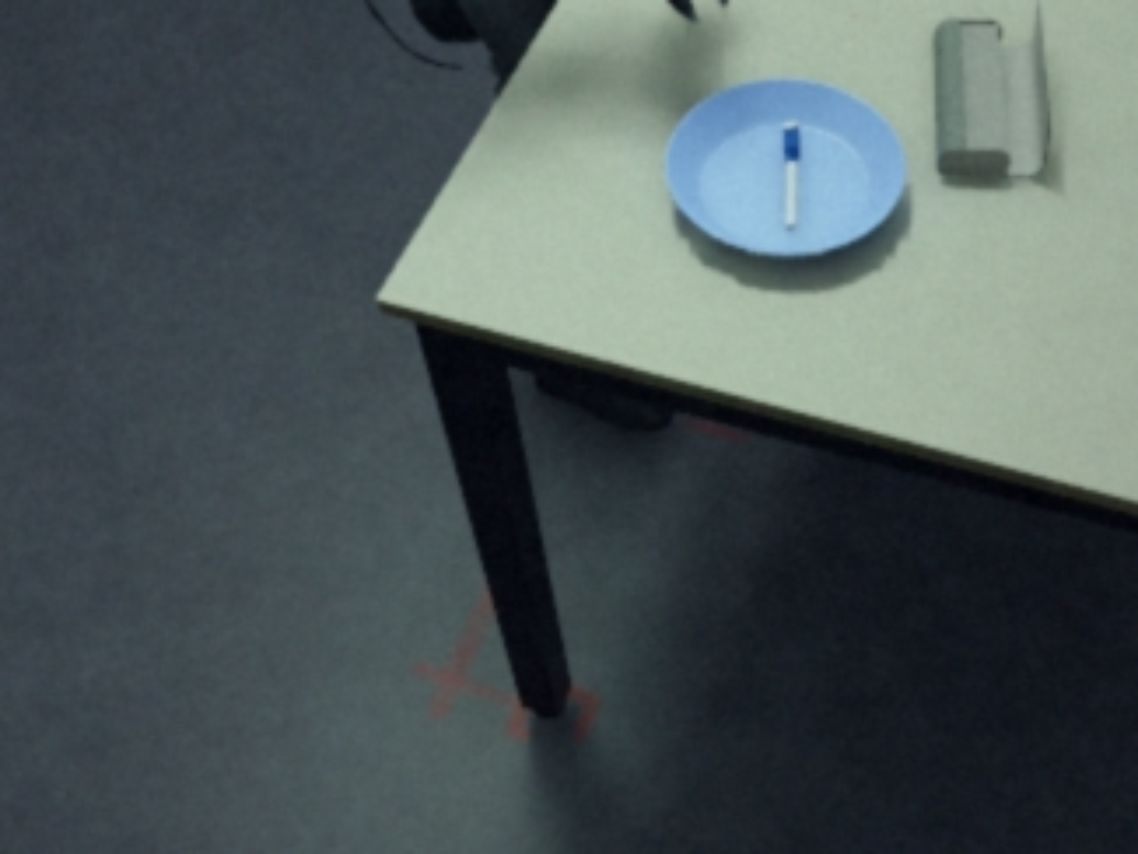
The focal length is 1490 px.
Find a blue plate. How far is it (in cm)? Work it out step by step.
Pixel: (849, 180)
Opposite edges: (666, 166), (906, 166)
Apparent span = 906 − 666 = 240 px
Real span ≈ 18.7 cm
Depth = focal length × real span / apparent span = 1490 × 18.7 / 240 = 116.1 cm
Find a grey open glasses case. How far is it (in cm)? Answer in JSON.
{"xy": [968, 57], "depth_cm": 121.8}
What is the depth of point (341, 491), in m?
1.96
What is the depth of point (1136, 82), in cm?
124.2
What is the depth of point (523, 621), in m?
1.57
